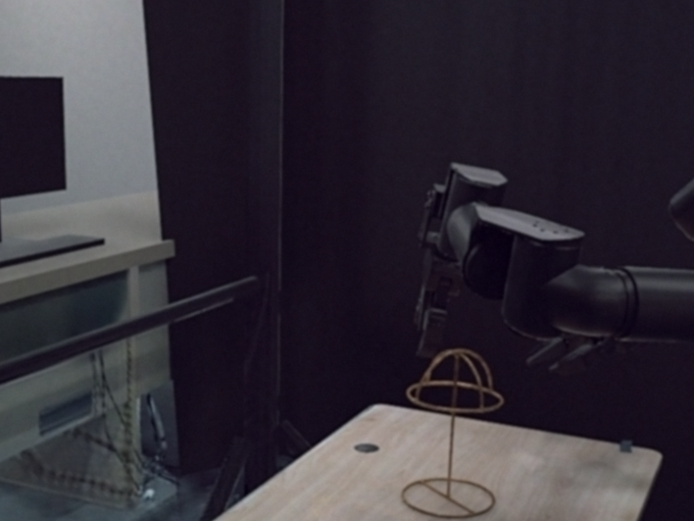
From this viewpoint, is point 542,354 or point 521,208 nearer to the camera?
point 542,354

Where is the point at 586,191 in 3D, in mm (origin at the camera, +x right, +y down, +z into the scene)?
(690, -198, 2858)

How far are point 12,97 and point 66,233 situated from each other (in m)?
0.492

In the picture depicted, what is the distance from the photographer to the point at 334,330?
10.476 feet

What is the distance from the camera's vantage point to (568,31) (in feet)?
9.191

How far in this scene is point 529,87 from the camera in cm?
283.6

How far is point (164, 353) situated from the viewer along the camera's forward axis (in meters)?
3.119

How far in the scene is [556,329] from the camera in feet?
3.758

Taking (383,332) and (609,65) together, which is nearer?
(609,65)

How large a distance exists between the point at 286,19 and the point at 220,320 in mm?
991

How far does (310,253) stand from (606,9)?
118.0 cm

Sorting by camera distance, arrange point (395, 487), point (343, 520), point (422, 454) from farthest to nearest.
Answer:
1. point (422, 454)
2. point (395, 487)
3. point (343, 520)

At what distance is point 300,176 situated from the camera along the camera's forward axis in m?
3.229

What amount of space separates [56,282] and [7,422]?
376mm

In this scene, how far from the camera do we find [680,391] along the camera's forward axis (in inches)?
112.06

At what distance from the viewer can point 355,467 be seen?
1787 millimetres

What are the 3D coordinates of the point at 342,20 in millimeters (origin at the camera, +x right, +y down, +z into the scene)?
(-13, -726, 3003)
